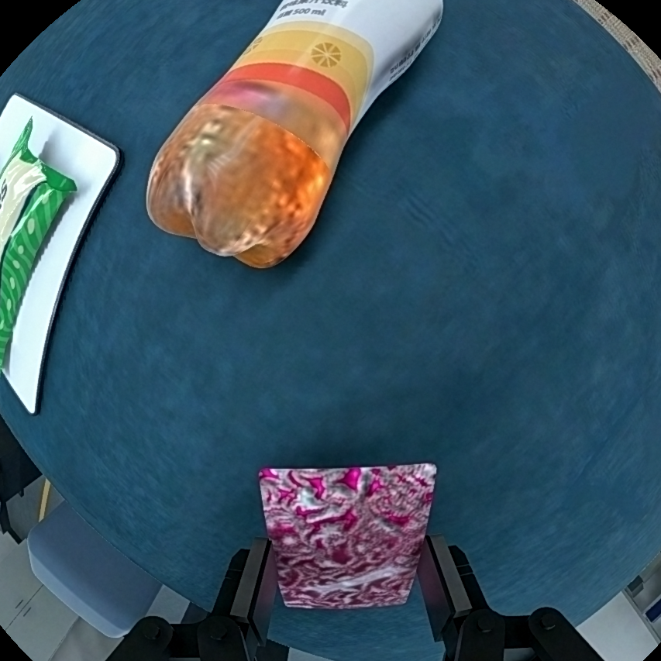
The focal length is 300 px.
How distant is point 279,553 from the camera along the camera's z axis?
85 millimetres

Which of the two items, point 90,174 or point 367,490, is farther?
point 90,174

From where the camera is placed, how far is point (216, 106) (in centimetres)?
6.8

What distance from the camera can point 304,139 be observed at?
7.8cm

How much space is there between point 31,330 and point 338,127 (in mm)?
244

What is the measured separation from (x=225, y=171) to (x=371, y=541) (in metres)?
0.125

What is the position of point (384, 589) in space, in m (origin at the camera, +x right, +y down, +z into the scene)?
(0.022, 0.106, 0.089)

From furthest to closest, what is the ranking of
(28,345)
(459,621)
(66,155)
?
(28,345)
(66,155)
(459,621)

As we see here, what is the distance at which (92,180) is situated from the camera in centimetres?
12.9

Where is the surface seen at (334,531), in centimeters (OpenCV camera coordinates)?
(0.1, 6.7, 8.5)

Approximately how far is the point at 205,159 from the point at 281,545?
0.125m

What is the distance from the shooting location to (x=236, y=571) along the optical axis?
7.2 centimetres

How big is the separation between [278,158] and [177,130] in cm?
3.7

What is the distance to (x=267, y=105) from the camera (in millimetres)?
70

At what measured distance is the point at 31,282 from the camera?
14.1cm

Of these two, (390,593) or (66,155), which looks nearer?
(390,593)

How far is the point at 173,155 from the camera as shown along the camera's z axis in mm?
70

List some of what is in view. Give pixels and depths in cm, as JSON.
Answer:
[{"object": "green snack bag", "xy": [12, 258], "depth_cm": 11.4}, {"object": "pink marbled card", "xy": [363, 558], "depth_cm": 8.6}, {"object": "orange drink bottle", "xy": [232, 173], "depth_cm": 7.1}]
